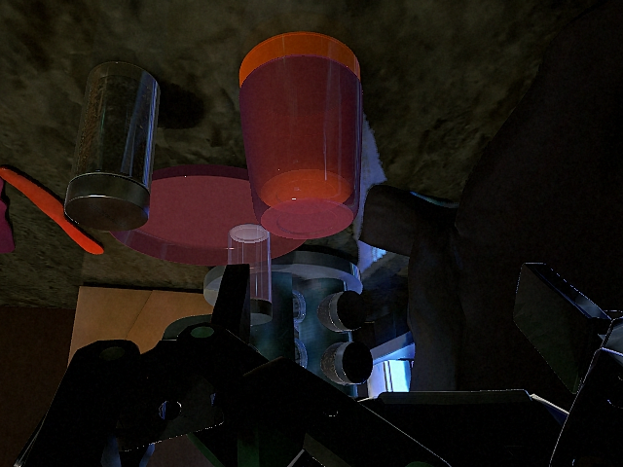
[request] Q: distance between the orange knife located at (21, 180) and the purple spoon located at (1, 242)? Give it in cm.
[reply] 13.9
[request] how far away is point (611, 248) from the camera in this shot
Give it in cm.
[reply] 39.1
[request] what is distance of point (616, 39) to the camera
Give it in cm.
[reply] 28.7
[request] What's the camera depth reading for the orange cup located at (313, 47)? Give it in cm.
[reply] 27.8
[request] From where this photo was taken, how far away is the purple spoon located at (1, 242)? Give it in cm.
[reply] 49.8
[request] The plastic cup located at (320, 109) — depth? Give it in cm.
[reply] 26.4
